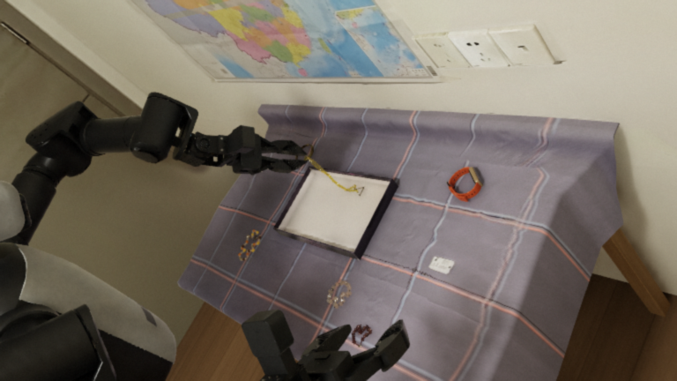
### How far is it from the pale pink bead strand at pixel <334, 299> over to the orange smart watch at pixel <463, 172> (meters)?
0.38 metres

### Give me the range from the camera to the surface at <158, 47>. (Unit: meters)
1.92 metres

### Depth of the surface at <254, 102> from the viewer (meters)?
1.90 metres

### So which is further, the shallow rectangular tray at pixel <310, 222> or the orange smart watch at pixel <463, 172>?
The shallow rectangular tray

